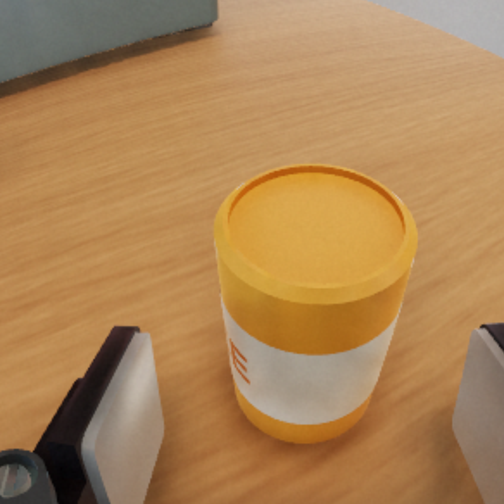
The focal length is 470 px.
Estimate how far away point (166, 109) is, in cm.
27.5
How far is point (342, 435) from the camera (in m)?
0.126
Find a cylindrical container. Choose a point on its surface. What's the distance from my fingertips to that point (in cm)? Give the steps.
Where the fingertips would meet: at (310, 368), depth ≈ 10.8 cm
Cylindrical container: at (306, 346), depth ≈ 8.9 cm
Ahead = object depth − fingertip depth = 8.9 − 10.8 = -1.9 cm
Right of the fingertips ≈ -0.2 cm
Down from the fingertips ≈ -1.1 cm
Total distance = √(ahead² + right² + down²) = √((-1.9)² + (-0.2)² + (-1.1)²) = 2.2 cm
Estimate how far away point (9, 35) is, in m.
0.273
